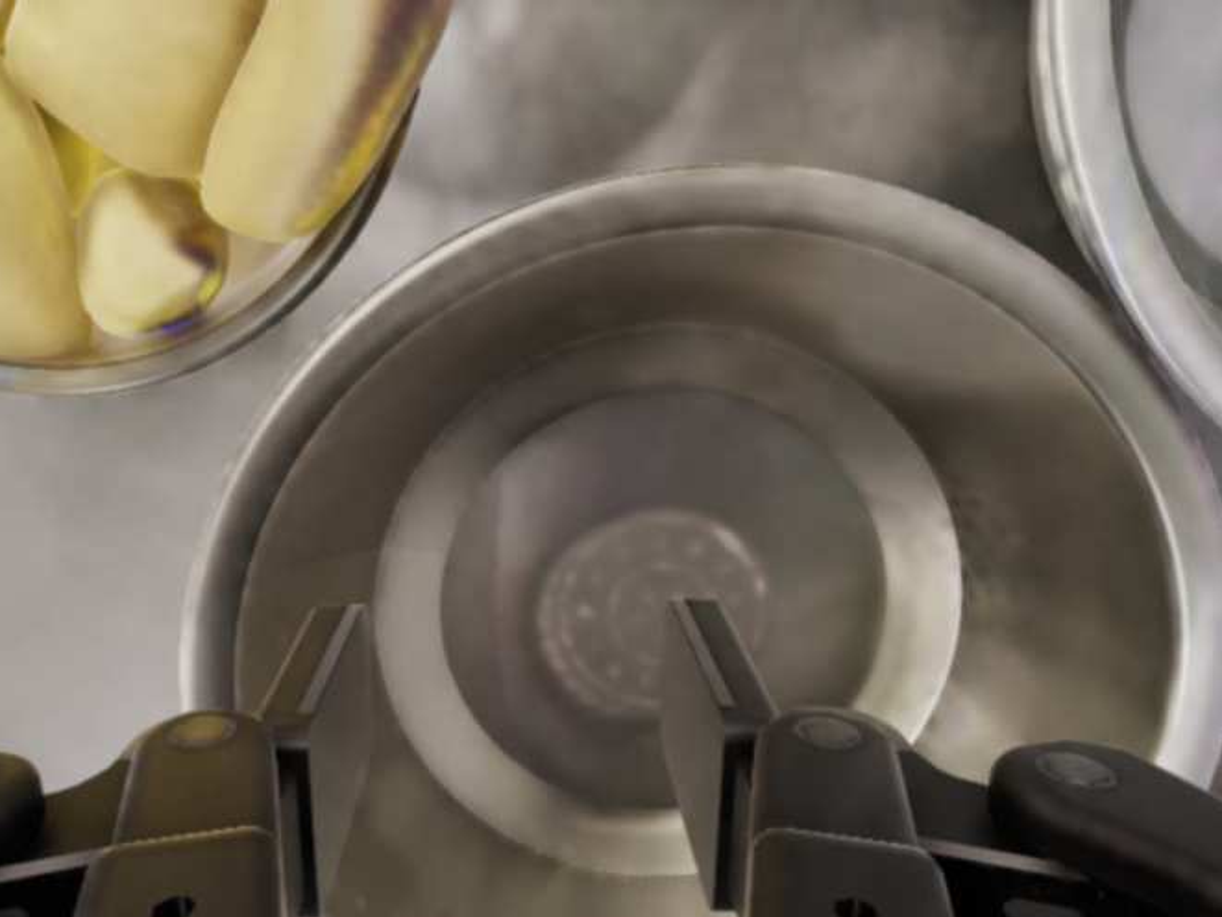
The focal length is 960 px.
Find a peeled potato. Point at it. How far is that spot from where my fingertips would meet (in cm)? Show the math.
Where the fingertips would meet: pixel (516, 662), depth ≈ 13.2 cm
Peeled potato: pixel (296, 84), depth ≈ 18.3 cm
Ahead = object depth - fingertip depth = 18.3 - 13.2 = 5.1 cm
Right of the fingertips ≈ -4.2 cm
Down from the fingertips ≈ -10.4 cm
Total distance = sqrt(ahead^2 + right^2 + down^2) = sqrt(5.1^2 + (-4.2)^2 + (-10.4)^2) = 12.3 cm
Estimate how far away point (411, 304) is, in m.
0.193
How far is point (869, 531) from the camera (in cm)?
27.4
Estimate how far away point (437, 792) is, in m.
0.287
